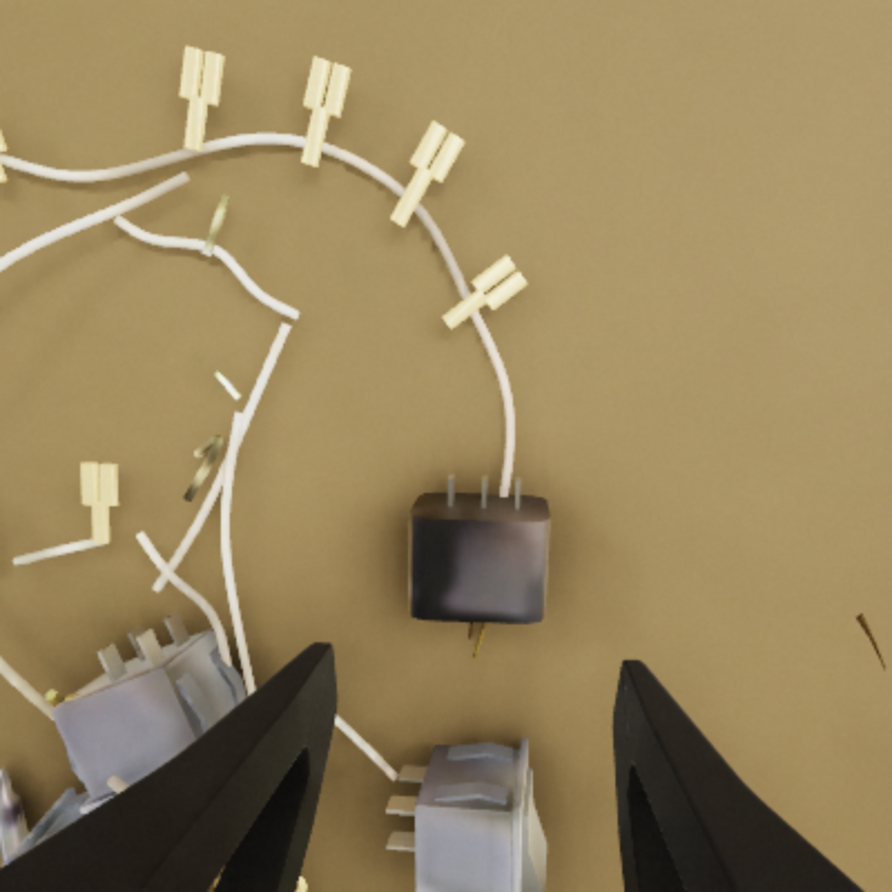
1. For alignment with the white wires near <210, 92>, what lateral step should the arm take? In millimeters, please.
54 mm to the left.
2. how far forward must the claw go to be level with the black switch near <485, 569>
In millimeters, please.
Roughly 29 mm.
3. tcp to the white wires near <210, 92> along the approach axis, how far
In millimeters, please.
Roughly 69 mm.
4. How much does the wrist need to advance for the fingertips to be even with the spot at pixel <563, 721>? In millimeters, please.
Roughly 37 mm.
